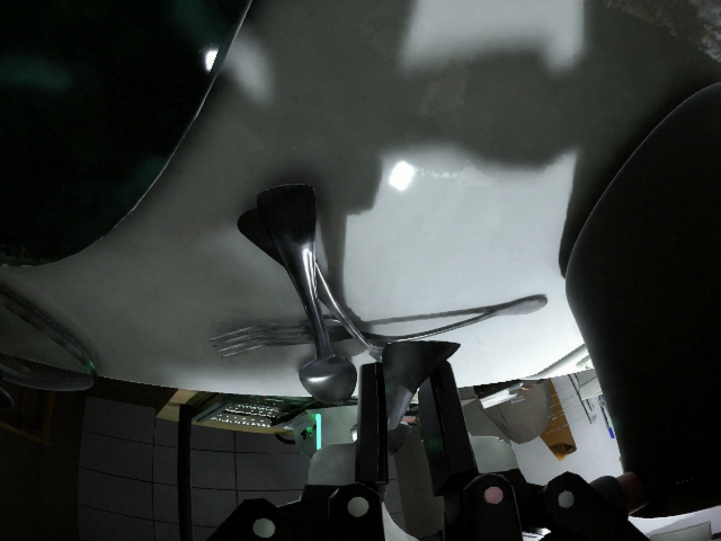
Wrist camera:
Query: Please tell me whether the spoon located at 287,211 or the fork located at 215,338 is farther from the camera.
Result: the fork
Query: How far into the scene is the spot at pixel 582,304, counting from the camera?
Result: 12.0 centimeters
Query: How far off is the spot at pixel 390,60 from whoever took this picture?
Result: 6.4 centimeters
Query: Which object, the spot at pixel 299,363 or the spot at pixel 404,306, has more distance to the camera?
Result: the spot at pixel 299,363
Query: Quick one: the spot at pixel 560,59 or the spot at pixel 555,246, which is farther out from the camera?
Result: the spot at pixel 555,246
